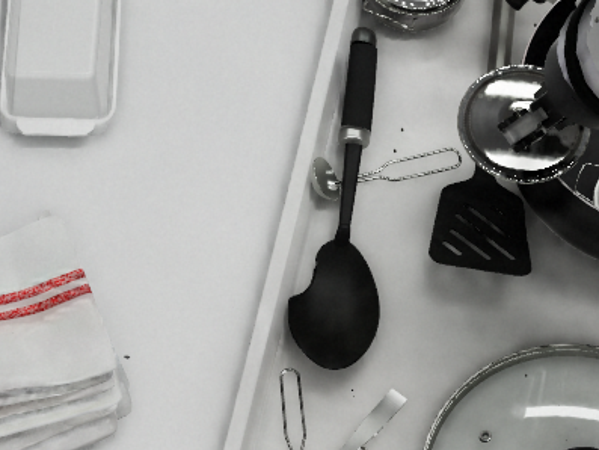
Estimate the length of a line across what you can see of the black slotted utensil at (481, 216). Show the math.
Actual size ≈ 7.2 cm
Endpoints: (437, 210), (526, 224)
Size in pixels = √((526 − 437)² + (224 − 210)²) = 90 px
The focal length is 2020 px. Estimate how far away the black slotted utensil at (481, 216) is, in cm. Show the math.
Depth = focal length × actual size ÷ size in pixels = 2020 × 7.2 ÷ 90 = 161.6 cm
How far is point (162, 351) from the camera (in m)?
1.636
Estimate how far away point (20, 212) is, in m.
1.686
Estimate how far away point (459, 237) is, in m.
1.655
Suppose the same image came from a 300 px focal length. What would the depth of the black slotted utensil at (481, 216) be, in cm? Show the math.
Depth = focal length × actual size ÷ size in pixels = 300 × 7.2 ÷ 90 = 24.0 cm
